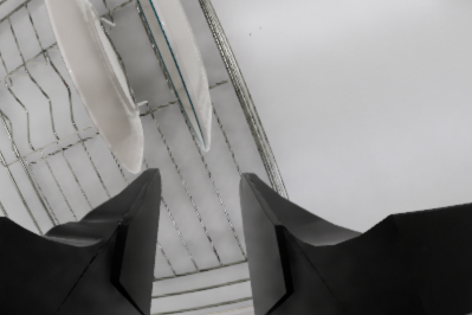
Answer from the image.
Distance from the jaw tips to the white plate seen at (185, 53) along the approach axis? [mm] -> 65 millimeters
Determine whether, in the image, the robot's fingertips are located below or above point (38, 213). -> above
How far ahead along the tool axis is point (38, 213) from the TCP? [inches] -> 5.0 inches
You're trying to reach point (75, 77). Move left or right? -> left
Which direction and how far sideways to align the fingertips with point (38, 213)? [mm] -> 226 millimeters to the left
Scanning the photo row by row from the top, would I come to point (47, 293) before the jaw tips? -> no
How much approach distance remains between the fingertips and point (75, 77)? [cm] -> 6.1 centimeters
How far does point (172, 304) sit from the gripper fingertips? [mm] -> 375 millimeters
